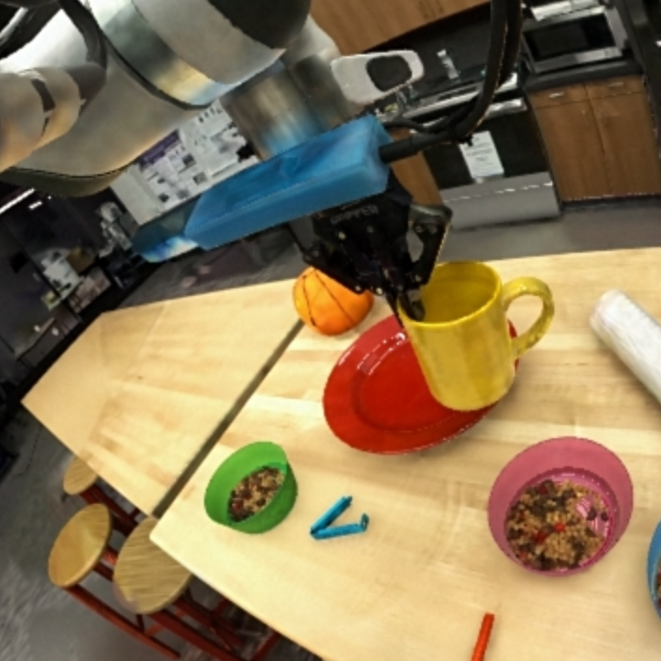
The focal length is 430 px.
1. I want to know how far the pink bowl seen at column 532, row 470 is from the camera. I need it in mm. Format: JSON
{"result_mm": 342}
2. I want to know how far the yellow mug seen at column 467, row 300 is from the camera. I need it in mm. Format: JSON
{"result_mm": 380}
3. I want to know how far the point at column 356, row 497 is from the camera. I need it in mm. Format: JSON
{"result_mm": 443}
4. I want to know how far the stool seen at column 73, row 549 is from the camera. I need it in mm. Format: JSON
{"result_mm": 1105}
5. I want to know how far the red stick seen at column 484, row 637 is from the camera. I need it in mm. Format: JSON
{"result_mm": 259}
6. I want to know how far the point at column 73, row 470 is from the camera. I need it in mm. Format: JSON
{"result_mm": 1526}
